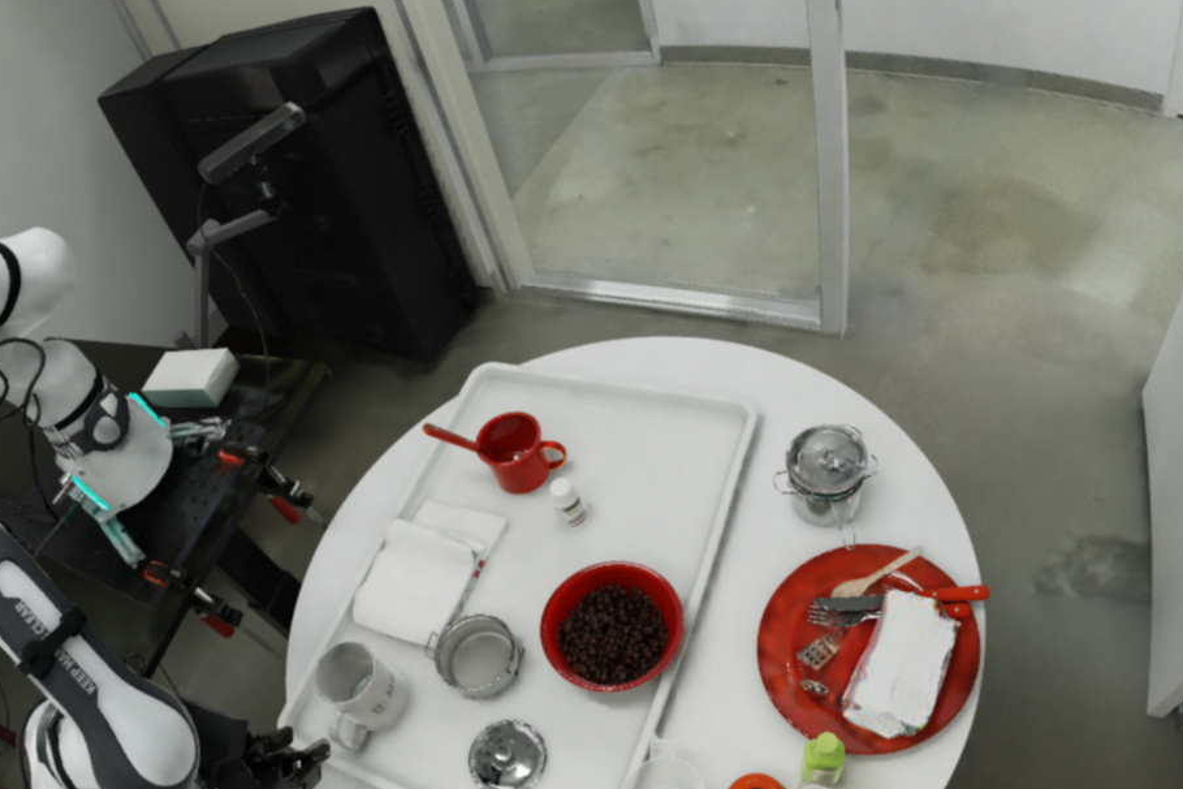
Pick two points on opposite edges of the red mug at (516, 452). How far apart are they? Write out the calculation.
Real span ≈ 11.2 cm
Opposite edges: (486, 422), (545, 480)
Apparent span = √((545 − 486)² + (480 − 422)²) = 83 px
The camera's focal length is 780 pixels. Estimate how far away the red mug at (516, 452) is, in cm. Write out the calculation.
Distance = focal length × real span / apparent span = 780 × 11.2 / 83 = 105.3 cm
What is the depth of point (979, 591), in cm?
78.8
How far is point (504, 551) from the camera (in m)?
1.016
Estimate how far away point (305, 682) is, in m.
0.930
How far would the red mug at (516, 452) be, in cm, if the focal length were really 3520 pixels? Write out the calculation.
Distance = focal length × real span / apparent span = 3520 × 11.2 / 83 = 475.0 cm
